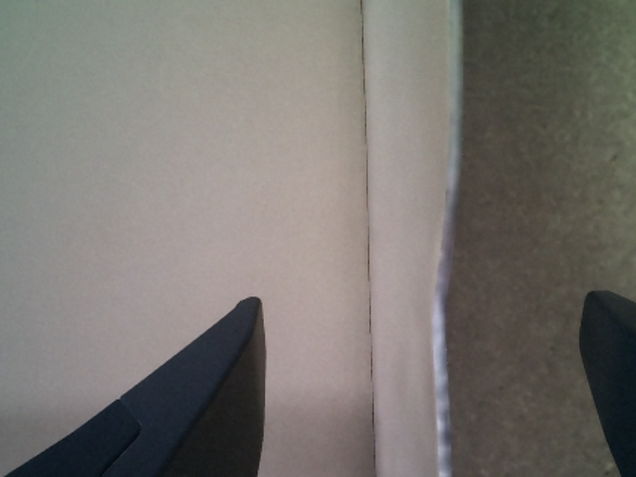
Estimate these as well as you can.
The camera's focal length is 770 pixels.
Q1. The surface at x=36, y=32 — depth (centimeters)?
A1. It's about 19.8 cm away.

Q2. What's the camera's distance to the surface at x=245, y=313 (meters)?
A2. Its depth is about 0.098 m.

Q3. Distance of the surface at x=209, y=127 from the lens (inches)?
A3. I'd estimate 7.8 in.

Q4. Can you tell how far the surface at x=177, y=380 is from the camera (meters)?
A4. Close to 0.078 m.

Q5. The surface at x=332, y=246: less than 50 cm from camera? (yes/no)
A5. Yes.

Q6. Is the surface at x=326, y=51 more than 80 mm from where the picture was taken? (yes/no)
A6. Yes.

